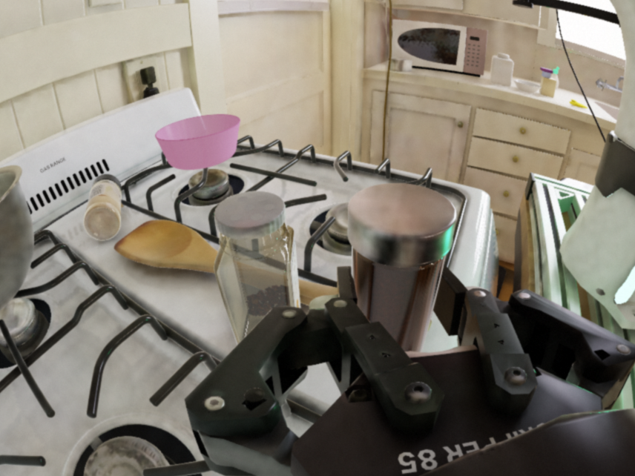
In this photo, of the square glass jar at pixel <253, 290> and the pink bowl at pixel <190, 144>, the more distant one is the pink bowl.
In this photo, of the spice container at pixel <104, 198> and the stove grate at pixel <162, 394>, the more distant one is the spice container.
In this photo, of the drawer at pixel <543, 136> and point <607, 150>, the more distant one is the drawer at pixel <543, 136>.
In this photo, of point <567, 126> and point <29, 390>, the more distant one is point <567, 126>.
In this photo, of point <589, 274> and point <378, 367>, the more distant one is point <589, 274>.
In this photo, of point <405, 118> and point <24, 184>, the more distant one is point <405, 118>.
